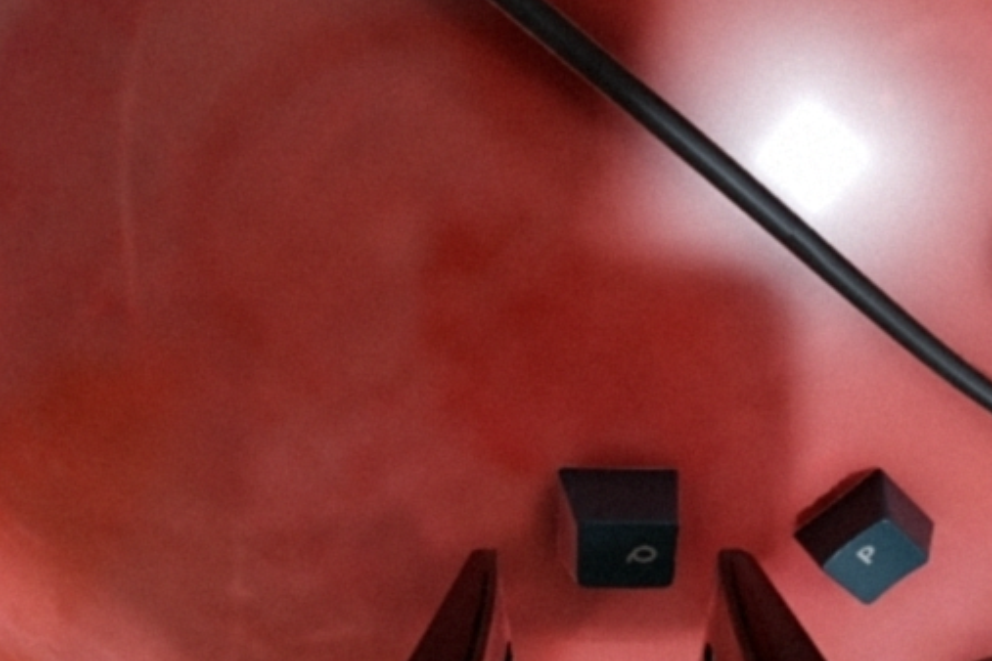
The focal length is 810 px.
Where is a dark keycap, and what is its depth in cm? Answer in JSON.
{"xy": [632, 507], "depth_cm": 11.1}
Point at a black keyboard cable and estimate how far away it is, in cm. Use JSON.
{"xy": [963, 376], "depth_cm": 10.6}
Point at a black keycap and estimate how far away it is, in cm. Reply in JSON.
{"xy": [863, 519], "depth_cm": 11.2}
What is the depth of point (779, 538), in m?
0.12
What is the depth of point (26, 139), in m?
0.10
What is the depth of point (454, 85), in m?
0.10
